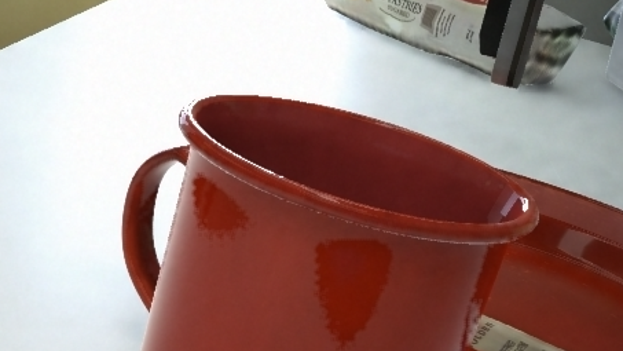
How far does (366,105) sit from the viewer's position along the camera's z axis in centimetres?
73.6

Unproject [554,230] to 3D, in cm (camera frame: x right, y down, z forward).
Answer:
(11.4, 2.6, 52.8)

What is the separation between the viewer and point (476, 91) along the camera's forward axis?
903mm

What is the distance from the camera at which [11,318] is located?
320 mm

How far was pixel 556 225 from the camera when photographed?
0.529m

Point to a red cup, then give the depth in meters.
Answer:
(272, 336), 0.248 meters

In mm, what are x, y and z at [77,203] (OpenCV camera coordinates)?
(-88, 10, 422)

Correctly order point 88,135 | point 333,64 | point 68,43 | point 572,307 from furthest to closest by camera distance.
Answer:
1. point 333,64
2. point 68,43
3. point 88,135
4. point 572,307

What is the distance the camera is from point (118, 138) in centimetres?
51.6

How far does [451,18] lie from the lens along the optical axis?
3.275 ft

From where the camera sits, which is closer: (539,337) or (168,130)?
(539,337)

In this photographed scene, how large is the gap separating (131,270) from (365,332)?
0.324ft

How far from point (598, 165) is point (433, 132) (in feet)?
0.409

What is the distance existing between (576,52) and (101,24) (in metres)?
0.768

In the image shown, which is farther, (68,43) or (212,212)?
(68,43)

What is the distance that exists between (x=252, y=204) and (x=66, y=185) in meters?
0.209

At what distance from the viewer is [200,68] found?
70.5cm

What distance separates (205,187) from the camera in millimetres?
257
